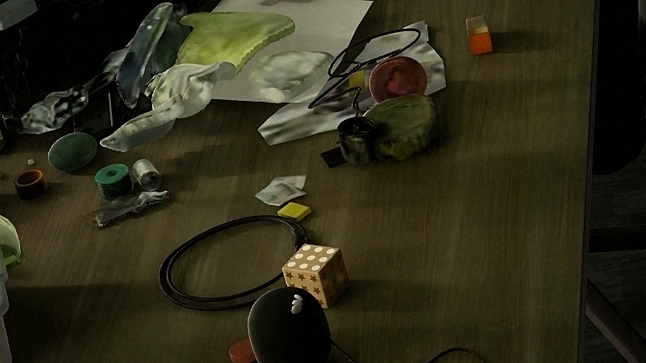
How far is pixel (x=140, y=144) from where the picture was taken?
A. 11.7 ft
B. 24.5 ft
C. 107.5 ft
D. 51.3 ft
A
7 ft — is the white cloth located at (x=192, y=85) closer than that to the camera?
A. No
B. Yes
A
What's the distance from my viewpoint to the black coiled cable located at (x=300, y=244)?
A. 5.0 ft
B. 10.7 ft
B
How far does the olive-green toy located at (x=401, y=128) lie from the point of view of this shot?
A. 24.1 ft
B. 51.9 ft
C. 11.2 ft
C
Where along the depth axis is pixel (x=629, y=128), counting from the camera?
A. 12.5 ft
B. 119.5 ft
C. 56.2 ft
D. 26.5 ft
A
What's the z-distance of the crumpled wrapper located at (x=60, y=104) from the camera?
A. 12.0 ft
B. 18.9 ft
A
